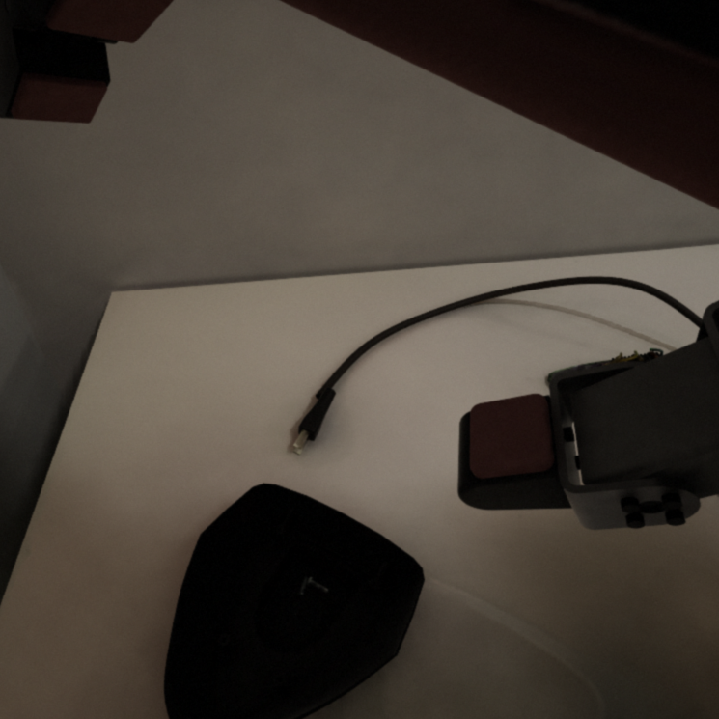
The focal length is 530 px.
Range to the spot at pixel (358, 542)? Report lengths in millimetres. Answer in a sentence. Measured from the camera, the spot at pixel (358, 542) is 336 mm away.
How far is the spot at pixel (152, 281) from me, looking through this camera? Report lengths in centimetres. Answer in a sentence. The spot at pixel (152, 281) is at a depth of 61.0 cm.
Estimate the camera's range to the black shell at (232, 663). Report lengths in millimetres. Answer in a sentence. The black shell at (232, 663) appears at a camera distance of 290 mm.
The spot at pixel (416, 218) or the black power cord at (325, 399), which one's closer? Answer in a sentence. Of the black power cord at (325, 399) and the spot at pixel (416, 218), the lower depth value goes to the black power cord at (325, 399).
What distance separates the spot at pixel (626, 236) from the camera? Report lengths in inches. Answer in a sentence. In camera coordinates, the spot at pixel (626, 236) has a depth of 27.3 in.
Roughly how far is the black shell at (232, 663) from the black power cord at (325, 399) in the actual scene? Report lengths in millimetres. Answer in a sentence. distance from the black shell at (232, 663) to the black power cord at (325, 399) is roughly 210 mm
